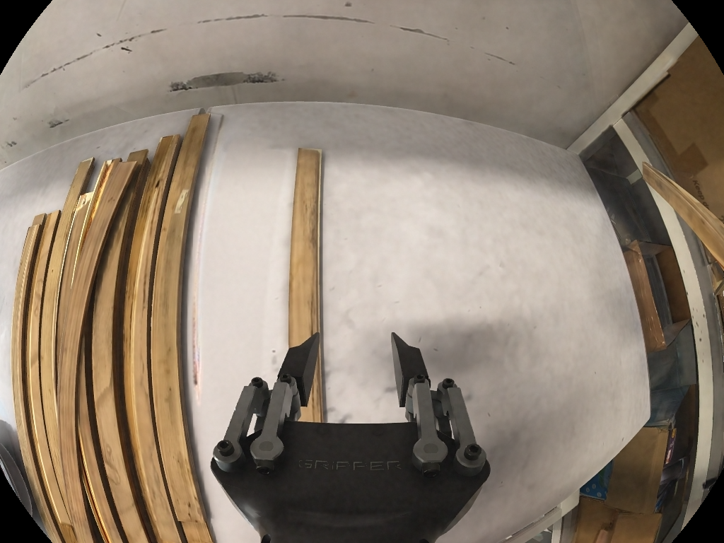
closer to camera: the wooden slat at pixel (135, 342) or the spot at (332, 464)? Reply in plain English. Looks like the spot at (332, 464).
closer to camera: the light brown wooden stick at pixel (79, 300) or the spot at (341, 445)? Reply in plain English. Looks like the spot at (341, 445).
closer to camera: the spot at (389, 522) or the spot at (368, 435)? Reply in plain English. Looks like the spot at (389, 522).
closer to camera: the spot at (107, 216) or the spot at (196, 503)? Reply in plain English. Looks like the spot at (196, 503).
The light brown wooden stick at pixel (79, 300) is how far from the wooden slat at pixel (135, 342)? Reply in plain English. Straight line: 8.3 centimetres.
